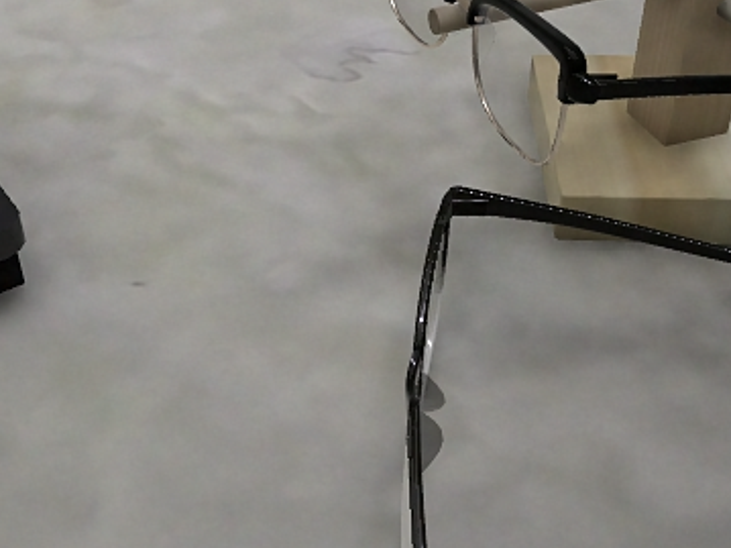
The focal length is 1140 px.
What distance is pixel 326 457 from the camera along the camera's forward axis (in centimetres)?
30.7

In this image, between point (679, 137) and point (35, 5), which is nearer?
point (679, 137)

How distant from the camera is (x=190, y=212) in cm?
39.3

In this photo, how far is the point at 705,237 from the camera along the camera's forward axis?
37.7 centimetres

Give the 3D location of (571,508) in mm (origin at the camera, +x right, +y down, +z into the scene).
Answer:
(52, 60, 294)

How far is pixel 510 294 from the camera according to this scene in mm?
360

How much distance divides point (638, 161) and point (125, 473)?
19.6cm

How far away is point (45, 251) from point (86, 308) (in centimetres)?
3.5

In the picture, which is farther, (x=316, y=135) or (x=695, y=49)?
(x=316, y=135)

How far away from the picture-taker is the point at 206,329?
34.6 cm

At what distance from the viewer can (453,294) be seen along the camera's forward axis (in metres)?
0.360

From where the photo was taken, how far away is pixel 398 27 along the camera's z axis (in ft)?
1.630

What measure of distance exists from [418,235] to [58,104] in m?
0.165

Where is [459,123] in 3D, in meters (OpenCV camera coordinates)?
(0.035, -0.057, 0.437)

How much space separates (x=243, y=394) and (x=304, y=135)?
13.8 cm

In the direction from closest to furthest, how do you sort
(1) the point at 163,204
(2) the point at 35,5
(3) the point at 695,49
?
(3) the point at 695,49 < (1) the point at 163,204 < (2) the point at 35,5

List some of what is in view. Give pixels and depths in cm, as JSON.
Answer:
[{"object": "browline glasses", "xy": [524, 60], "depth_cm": 31.0}]

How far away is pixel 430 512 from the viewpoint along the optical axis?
0.293m
